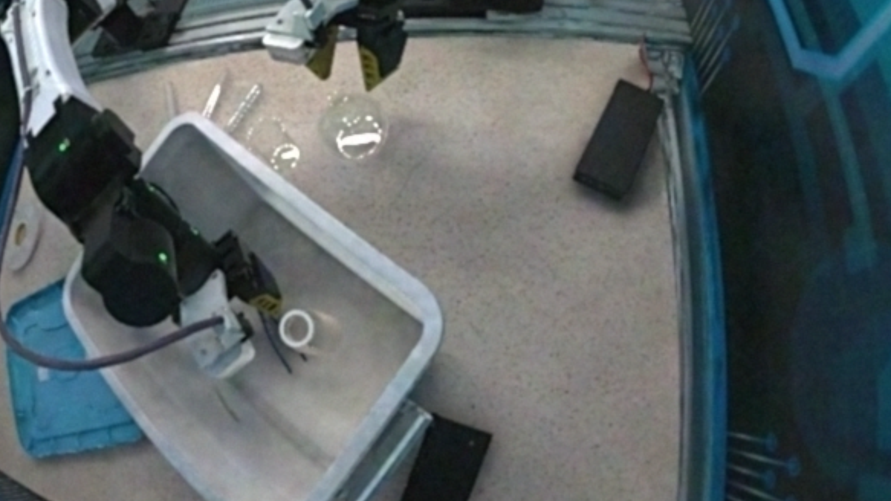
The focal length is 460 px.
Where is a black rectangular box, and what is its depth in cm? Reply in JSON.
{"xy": [596, 171], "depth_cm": 48.4}
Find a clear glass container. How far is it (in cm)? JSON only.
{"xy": [362, 129], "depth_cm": 47.6}
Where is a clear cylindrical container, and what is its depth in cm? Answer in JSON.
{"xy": [321, 339], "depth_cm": 40.5}
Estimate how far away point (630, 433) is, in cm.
43.5
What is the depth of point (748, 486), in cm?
37.3
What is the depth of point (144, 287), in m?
0.241
